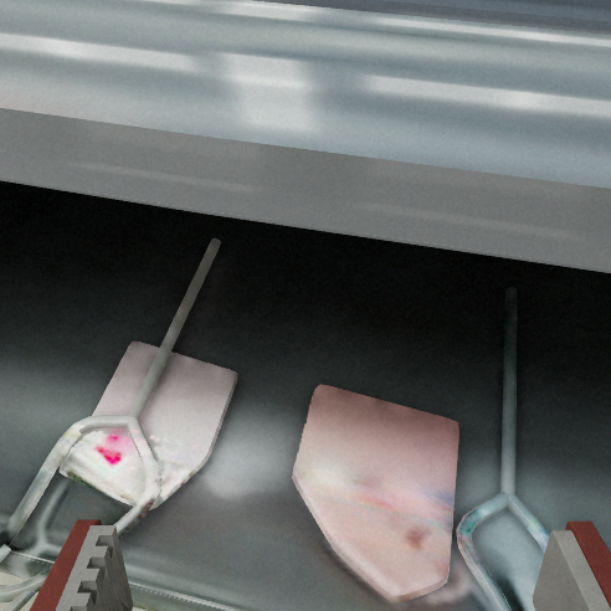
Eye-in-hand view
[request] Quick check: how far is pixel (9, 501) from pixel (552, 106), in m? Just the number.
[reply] 0.559
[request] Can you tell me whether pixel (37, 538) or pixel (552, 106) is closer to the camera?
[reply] pixel (552, 106)
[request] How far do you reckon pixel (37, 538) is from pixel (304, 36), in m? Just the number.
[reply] 0.511
